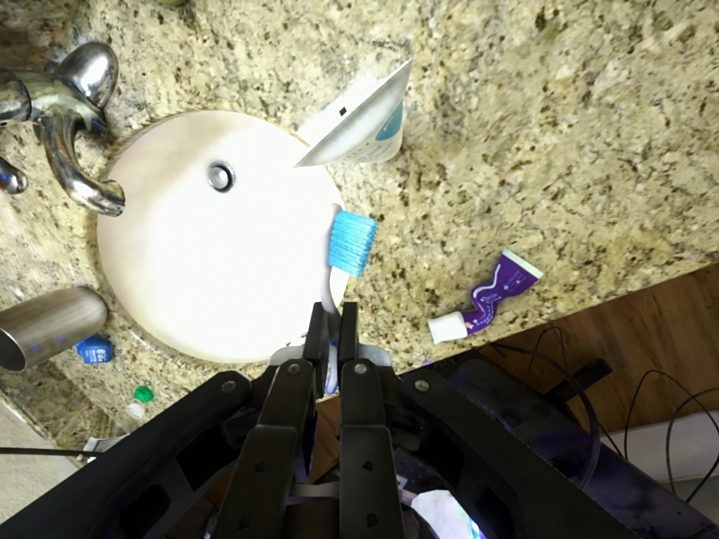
Q: What distance separates the metal tap @ 75,98 from the camera in cm?
A: 28.6 cm.
Q: Where along the depth axis is the point at 71,186, counting from the camera in cm?
A: 26.5 cm.
Q: How far off is the steel tumbler @ 69,323 from whoever took this picture in cm?
A: 37.1 cm.
Q: What's the depth to the purple tube @ 511,280 in cm?
A: 30.3 cm.
Q: Range to the point at 112,25 in cm?
A: 27.8 cm.
